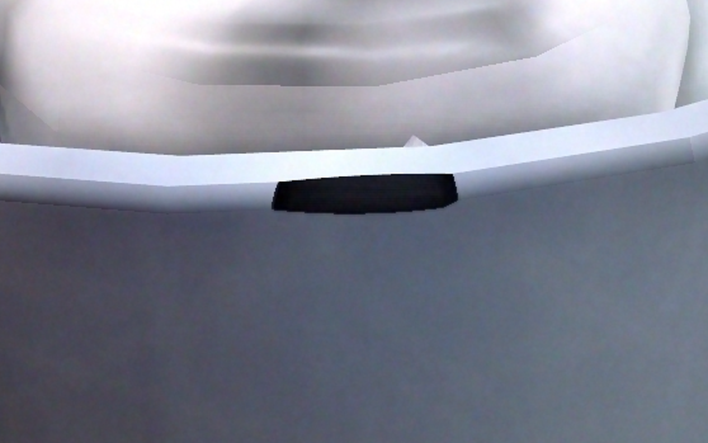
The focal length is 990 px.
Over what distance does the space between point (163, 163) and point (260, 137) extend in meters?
0.012

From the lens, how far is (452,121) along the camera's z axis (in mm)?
31

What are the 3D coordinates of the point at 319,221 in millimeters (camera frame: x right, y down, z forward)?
(-1, 0, 18)

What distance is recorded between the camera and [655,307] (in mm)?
21

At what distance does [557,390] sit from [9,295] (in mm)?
12

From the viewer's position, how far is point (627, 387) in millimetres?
22

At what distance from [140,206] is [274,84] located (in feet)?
0.041

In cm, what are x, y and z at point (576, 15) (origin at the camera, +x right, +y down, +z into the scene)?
(0.7, -0.7, 3.2)

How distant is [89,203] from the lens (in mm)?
18

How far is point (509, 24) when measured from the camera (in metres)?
0.031

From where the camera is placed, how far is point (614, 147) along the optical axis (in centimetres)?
1.8

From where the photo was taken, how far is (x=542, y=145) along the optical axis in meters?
0.019

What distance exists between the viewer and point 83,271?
1.9 cm

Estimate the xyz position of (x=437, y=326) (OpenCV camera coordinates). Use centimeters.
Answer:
(0.2, 0.2, 2.0)

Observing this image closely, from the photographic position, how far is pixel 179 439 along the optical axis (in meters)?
0.022
